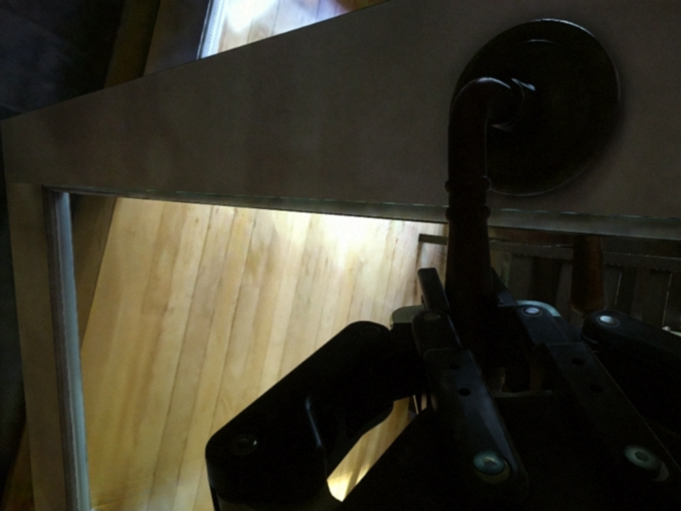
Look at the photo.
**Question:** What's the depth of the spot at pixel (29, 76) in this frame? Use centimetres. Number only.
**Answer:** 84.1

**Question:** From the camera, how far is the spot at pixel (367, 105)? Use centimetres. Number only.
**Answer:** 24.0

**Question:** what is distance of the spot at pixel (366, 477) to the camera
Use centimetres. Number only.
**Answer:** 8.3

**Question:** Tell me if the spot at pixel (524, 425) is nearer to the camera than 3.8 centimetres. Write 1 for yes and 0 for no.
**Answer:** 0

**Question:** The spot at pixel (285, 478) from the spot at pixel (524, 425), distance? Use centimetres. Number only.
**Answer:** 4.8

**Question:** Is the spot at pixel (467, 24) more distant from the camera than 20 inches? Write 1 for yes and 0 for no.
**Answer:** 0

